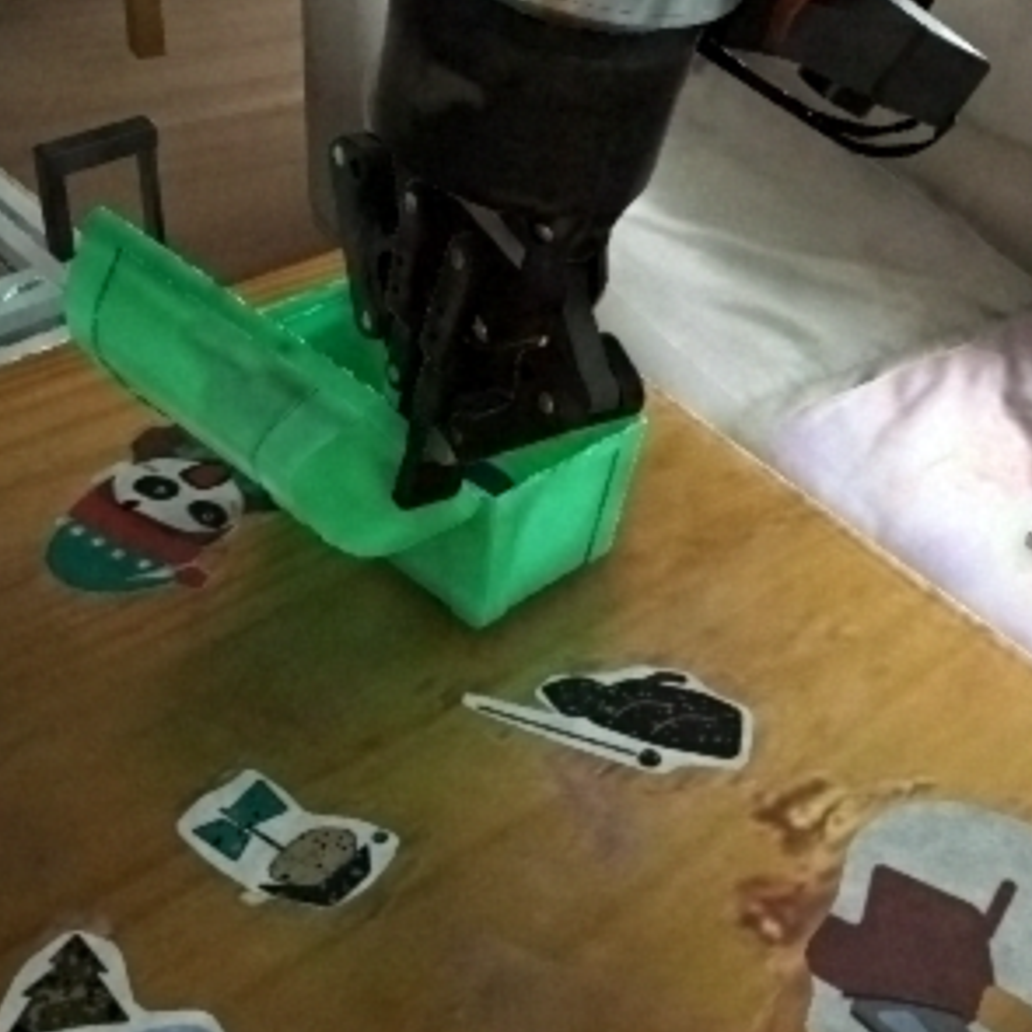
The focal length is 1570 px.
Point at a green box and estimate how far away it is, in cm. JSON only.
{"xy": [285, 397], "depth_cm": 45.1}
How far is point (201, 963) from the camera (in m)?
0.438
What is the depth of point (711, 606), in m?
0.577
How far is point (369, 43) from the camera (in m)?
2.203
